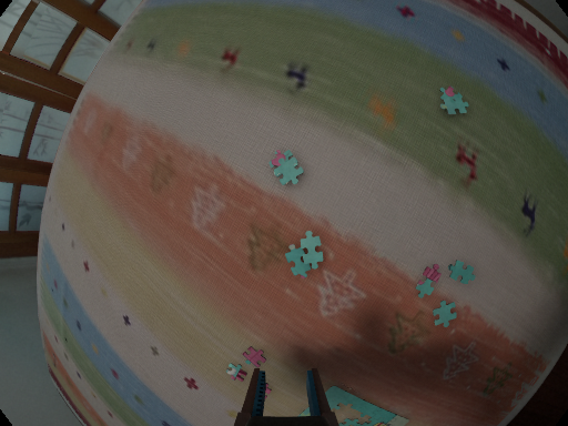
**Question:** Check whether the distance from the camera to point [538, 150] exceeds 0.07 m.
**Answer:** yes

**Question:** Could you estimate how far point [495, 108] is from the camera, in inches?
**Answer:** Roughly 5.6 in from the viewpoint.

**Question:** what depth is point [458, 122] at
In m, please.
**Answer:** That's 0.154 m.

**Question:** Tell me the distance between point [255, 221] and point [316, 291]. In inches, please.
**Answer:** That's roughly 3.0 in.

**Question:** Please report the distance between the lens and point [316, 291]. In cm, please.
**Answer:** It's 18.2 cm away.

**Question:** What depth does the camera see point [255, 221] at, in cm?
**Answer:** Close to 19.8 cm.

